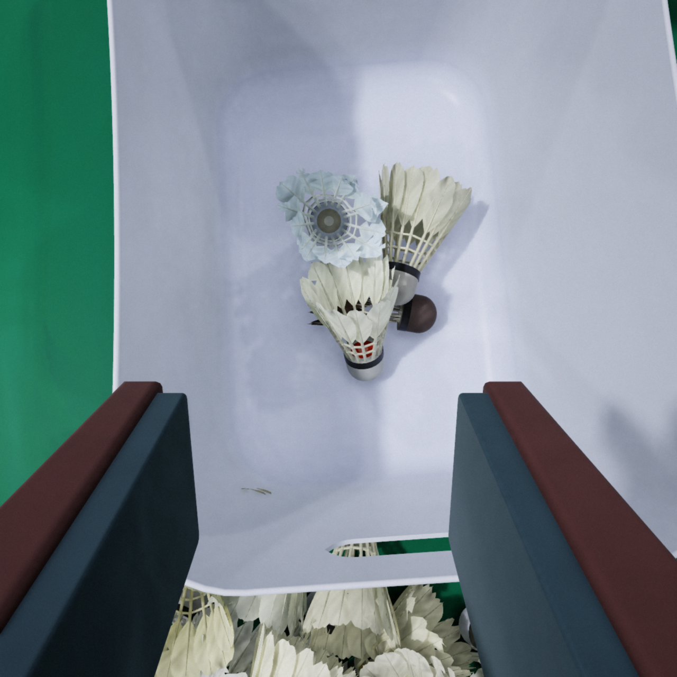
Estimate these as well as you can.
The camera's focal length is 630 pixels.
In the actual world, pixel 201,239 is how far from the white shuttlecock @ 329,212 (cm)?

I'd say 9.4 centimetres.

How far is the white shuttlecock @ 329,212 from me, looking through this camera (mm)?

About 426 millimetres from the camera.

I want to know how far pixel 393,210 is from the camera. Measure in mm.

About 406 millimetres from the camera.

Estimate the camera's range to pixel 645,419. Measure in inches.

11.3 inches, roughly.

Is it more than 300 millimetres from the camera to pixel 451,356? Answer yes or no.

yes

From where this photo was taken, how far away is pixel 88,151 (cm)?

Looks like 47.0 centimetres.

